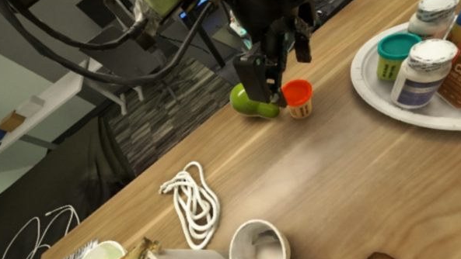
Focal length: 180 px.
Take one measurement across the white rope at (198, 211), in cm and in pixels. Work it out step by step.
Actual span ≈ 12.5 cm
Opposite edges: (176, 174), (212, 234)
Span in pixels = sqrt((212 - 176)^2 + (234 - 174)^2) = 70 px
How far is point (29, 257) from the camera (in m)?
0.56
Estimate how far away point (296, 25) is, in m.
0.20
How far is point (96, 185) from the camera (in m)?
0.65
